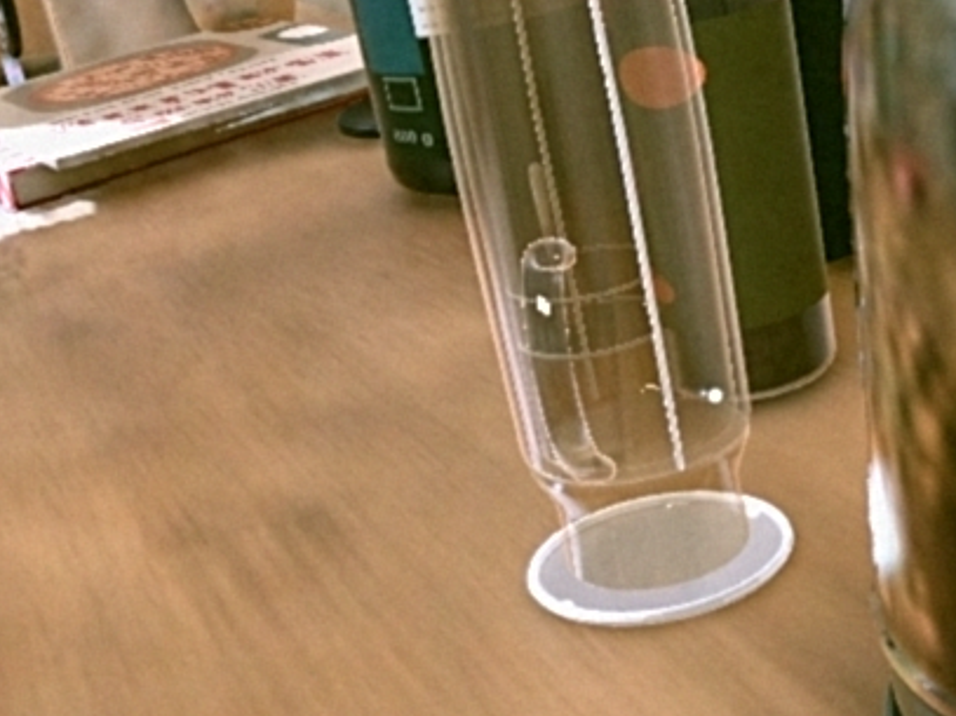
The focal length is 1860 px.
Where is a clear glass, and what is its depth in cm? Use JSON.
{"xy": [604, 409], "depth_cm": 41.6}
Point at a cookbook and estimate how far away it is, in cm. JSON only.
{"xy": [45, 109], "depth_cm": 107.2}
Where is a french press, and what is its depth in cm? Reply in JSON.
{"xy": [3, 19], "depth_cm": 119.8}
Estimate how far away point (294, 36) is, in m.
1.136
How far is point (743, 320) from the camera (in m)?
0.533
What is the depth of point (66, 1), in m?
1.275
